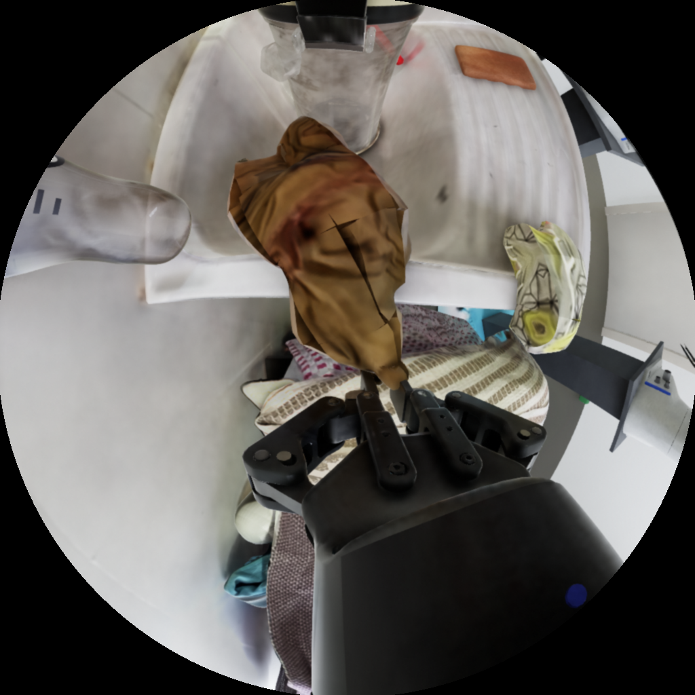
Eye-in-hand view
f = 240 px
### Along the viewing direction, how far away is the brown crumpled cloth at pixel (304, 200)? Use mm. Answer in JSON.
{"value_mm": 98}

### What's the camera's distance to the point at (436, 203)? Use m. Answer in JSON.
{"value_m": 0.236}

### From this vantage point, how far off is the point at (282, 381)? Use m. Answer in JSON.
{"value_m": 0.331}

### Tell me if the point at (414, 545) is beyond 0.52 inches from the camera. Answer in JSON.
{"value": true}

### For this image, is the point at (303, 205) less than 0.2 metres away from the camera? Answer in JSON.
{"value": true}

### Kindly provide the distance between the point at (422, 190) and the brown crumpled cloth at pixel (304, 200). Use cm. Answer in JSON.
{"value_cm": 24.8}

